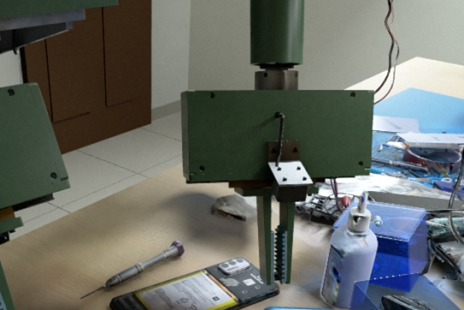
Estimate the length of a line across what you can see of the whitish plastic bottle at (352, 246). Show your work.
Actual size ≈ 12.4 cm
Edges: (337, 308), (367, 190)
Apparent size = √((367 − 337)² + (308 − 190)²) = 122 px
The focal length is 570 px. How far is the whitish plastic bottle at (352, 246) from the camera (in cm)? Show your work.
Distance = focal length × actual size / apparent size = 570 × 12.4 / 122 = 57.9 cm
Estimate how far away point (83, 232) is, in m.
0.680
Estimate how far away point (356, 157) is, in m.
0.473
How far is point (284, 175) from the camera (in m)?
0.440
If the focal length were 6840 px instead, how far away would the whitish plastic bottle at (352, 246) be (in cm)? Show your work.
Distance = focal length × actual size / apparent size = 6840 × 12.4 / 122 = 695.2 cm
